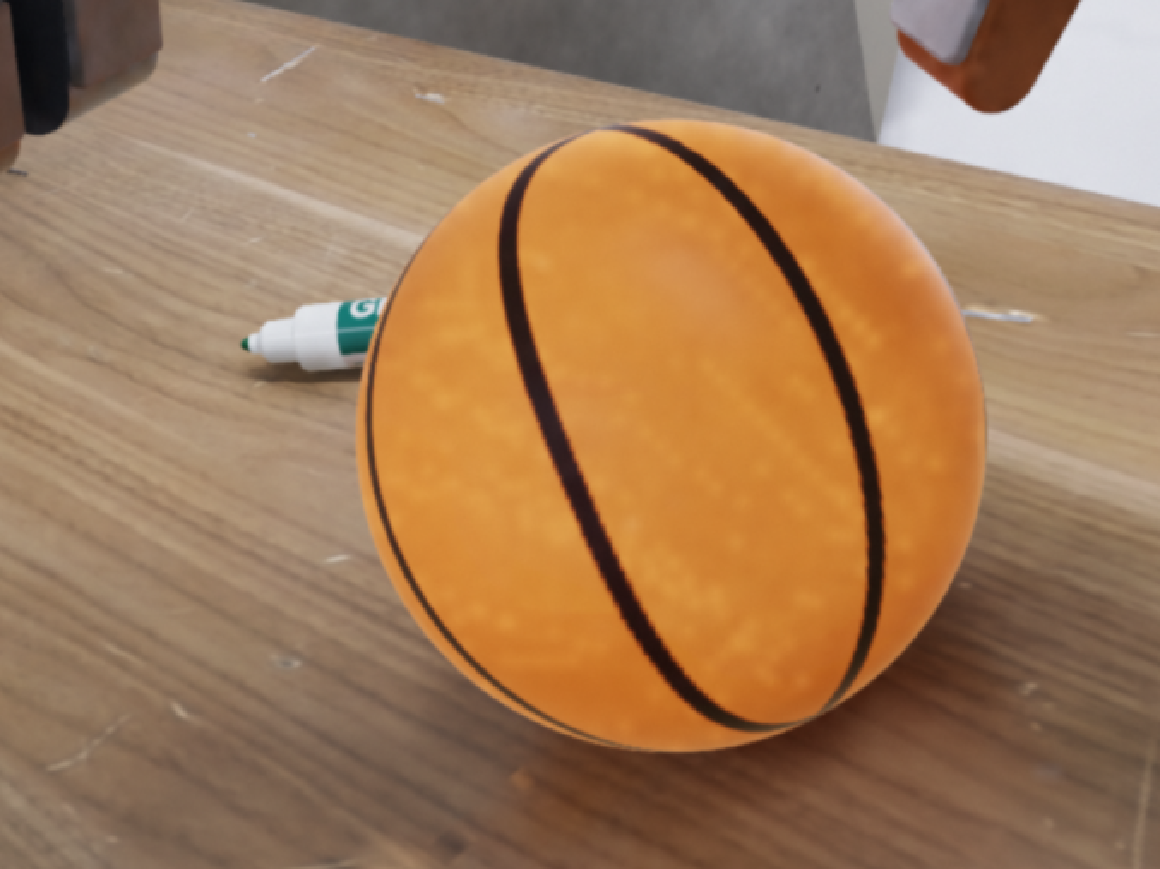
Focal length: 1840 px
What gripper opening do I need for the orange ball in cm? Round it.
Approximately 11 centimeters
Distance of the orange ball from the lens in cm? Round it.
Approximately 29 centimeters
